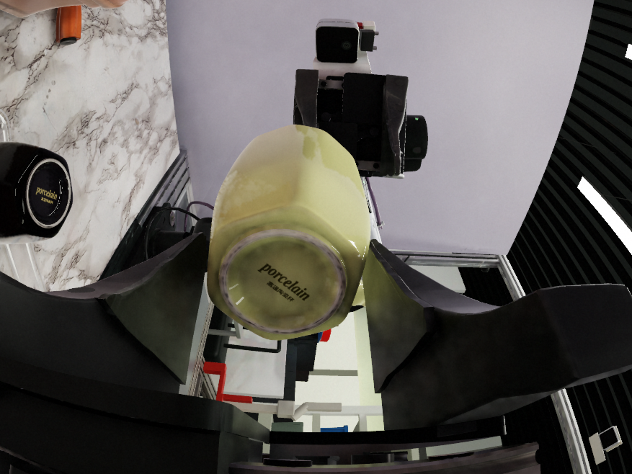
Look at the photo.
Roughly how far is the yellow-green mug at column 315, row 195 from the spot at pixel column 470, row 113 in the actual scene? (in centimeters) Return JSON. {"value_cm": 76.5}
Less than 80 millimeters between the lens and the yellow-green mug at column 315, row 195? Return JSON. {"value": false}
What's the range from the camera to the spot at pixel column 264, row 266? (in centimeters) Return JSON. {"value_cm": 12.8}
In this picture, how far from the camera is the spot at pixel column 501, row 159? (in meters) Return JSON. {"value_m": 0.814}
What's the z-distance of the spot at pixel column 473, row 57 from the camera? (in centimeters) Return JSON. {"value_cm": 65.3}
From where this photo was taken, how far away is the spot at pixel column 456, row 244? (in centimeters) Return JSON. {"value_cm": 99.7}
